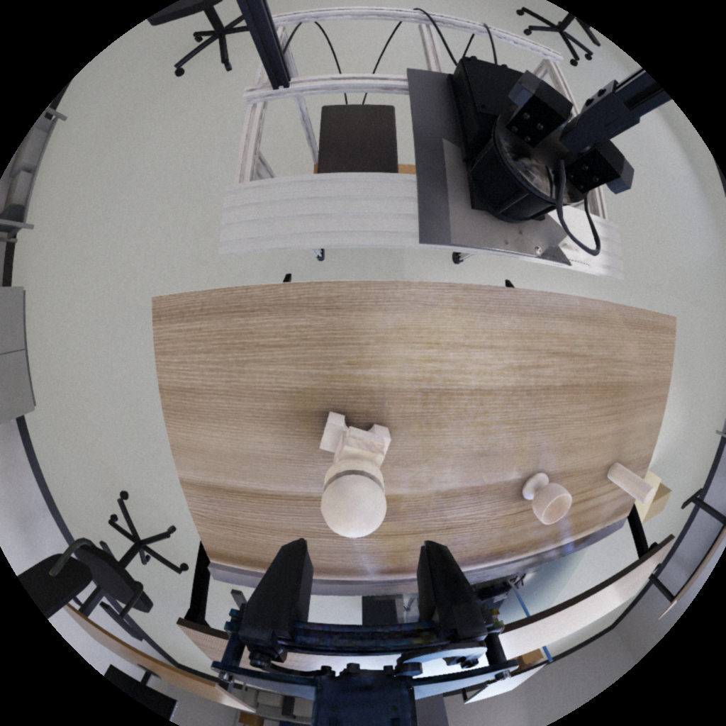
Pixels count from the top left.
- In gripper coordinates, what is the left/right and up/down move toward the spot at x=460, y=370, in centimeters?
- Aligning the claw with the spot at x=460, y=370 in the gripper's own frame takes 9.9 cm right and 4.7 cm up.
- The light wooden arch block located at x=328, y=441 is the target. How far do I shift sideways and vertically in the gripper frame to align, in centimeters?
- To line the gripper up with the light wooden arch block located at x=328, y=441 in its own frame, it should move 3.2 cm left and 1.3 cm down.
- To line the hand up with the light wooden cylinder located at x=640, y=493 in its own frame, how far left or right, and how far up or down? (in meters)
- To center the light wooden cylinder located at x=640, y=493 on the tool axis, the gripper moves 0.397 m right and 0.120 m down.
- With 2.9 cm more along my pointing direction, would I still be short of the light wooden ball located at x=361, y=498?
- yes
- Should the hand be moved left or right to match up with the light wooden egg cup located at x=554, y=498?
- Right, as far as I can tell.
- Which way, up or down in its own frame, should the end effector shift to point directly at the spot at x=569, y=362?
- To aim directly at the spot at x=569, y=362, the end effector must shift, in its own frame, up.
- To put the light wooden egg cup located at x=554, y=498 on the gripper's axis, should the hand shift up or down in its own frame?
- For pointing at the light wooden egg cup located at x=554, y=498, the required vertical shift in the end effector's frame is down.
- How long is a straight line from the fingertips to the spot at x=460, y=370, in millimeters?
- approx 211 mm
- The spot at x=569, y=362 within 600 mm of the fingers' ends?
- yes
